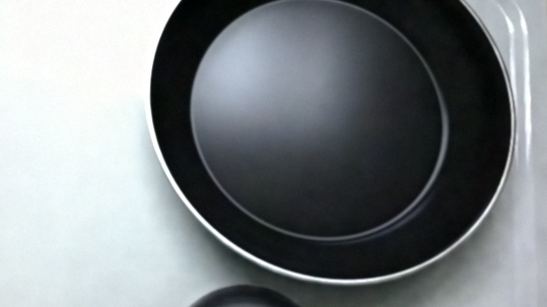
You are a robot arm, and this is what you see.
Distance, the black frying pan at [315, 155] to the point at [371, 266] (millimeters)?
Answer:
69 mm
From the camera's point of view, is the point at [371, 266] more than 390 mm away? Answer yes or no.
Answer:
No
If you measured from the camera, would the black frying pan at [315, 155] or the point at [357, 280] be closer?
Answer:
The point at [357, 280]
What is the depth value of the point at [408, 236] (millimeters)?
Answer:
253 mm
How far does the point at [121, 87] lie from the point of view of this shot (millimeters)?
Answer:
275 mm
